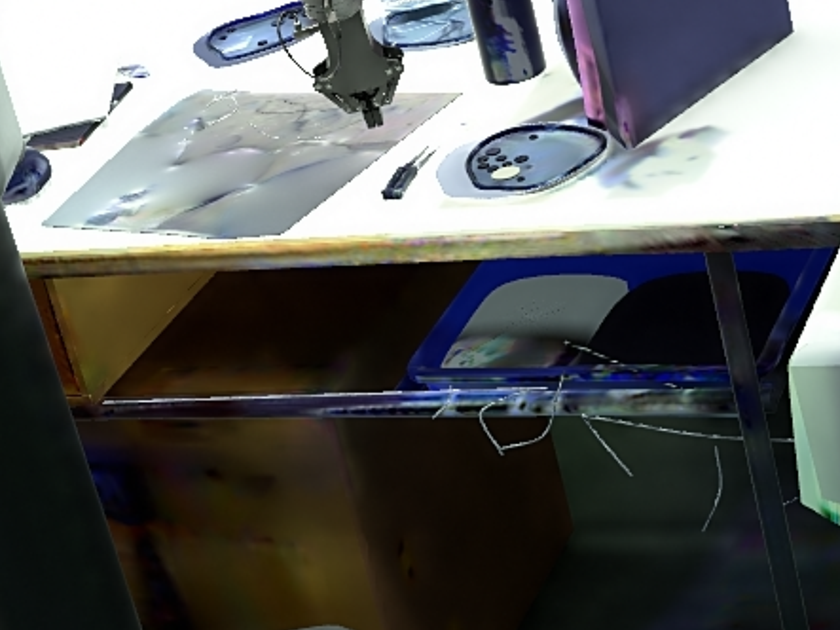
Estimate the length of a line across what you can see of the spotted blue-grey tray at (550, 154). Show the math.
Real size ≈ 16.7 cm
Edge pixels: (436, 174), (608, 145)
Size in pixels = √((608 - 436)² + (174 - 145)²) = 174 px
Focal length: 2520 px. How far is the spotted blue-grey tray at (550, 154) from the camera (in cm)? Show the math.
Depth = focal length × real size / size in pixels = 2520 × 16.7 / 174 = 241.9 cm
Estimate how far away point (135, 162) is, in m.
2.66
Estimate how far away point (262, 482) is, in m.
2.66
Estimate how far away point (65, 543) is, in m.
2.28
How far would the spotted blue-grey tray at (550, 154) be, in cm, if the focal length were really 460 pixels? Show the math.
Depth = focal length × real size / size in pixels = 460 × 16.7 / 174 = 44.1 cm
